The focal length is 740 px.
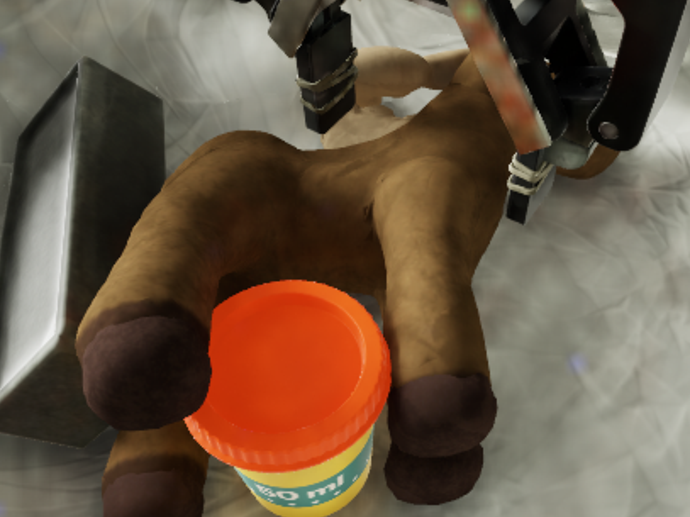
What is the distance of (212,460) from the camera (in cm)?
22.3

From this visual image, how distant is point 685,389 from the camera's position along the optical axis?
8.78 inches

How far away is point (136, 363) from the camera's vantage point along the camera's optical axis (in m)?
0.149

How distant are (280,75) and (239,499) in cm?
17.3

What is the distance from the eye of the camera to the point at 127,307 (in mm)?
157

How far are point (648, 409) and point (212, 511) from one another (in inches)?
5.24

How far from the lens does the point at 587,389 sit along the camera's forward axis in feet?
0.742

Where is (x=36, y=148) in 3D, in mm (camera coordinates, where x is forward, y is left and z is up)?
(272, 107, 38)

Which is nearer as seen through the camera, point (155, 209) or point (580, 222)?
point (155, 209)

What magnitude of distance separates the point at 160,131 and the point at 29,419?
0.359 ft

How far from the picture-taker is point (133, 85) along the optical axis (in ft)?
0.905

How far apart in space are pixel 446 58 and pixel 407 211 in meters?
0.090

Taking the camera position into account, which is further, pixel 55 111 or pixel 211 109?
pixel 211 109

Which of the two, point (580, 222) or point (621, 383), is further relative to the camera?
point (580, 222)

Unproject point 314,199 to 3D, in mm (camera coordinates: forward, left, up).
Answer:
(224, 9, 18)

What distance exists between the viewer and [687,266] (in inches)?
10.01

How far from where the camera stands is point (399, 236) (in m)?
0.205
